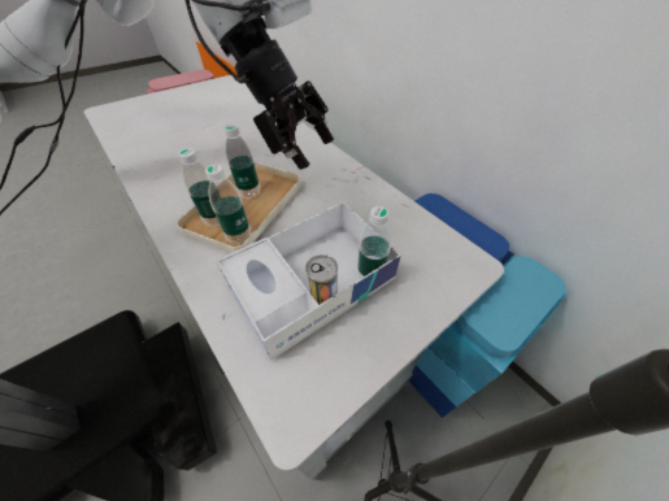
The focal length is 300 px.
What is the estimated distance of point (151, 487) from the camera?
2.512ft

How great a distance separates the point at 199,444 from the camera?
81.4 centimetres

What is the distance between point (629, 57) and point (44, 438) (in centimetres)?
145.1

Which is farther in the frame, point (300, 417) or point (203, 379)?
point (203, 379)

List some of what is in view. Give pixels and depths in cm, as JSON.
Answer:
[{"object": "clear water bottle", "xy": [250, 183], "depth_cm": 77.2}]

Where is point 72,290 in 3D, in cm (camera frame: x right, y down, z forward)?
(-105.4, 16.3, 127.6)

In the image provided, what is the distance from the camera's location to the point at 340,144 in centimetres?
120.7

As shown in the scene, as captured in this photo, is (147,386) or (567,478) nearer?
(567,478)

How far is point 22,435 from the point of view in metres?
0.733

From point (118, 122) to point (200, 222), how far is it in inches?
25.99

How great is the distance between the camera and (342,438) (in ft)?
2.754

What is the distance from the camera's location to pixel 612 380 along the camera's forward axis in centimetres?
12.5

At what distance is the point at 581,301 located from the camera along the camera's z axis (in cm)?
69.4

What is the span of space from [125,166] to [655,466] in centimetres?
138.9

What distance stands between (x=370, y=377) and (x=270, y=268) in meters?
0.268

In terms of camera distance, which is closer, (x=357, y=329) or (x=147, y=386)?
(x=357, y=329)

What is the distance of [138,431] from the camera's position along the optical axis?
0.839m

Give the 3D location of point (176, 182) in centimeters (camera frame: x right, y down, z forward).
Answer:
(-44.0, -19.2, 86.7)
